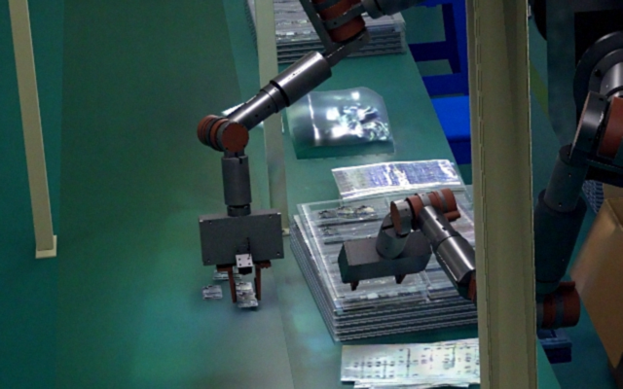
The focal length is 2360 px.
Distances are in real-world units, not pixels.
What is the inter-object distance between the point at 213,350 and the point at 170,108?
126.3 cm

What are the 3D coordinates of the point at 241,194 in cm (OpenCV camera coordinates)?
(-12.2, 0.1, 414.2)

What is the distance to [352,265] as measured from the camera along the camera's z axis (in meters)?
3.91

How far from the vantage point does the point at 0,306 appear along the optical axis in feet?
14.02

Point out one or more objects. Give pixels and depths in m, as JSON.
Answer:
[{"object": "printed sheet", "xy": [441, 355], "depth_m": 3.960}, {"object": "shiny bag", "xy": [315, 130], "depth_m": 4.892}, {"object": "clear tray", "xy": [366, 308], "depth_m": 4.019}]

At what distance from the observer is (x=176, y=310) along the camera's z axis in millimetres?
4211

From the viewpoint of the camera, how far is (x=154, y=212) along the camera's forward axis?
4652mm

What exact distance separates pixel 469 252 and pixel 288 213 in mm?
995

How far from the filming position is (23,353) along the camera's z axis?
4.08 meters

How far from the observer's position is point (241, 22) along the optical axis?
5767 millimetres

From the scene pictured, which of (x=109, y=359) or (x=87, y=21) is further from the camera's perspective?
(x=87, y=21)

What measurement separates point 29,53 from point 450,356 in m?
1.00

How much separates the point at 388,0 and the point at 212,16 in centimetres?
169.6

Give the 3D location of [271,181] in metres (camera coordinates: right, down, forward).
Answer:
(-0.077, -0.025, 4.482)

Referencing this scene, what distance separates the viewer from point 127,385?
394.2 cm

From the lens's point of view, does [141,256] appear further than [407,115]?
No

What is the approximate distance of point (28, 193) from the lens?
479.1 cm

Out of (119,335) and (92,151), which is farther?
(92,151)
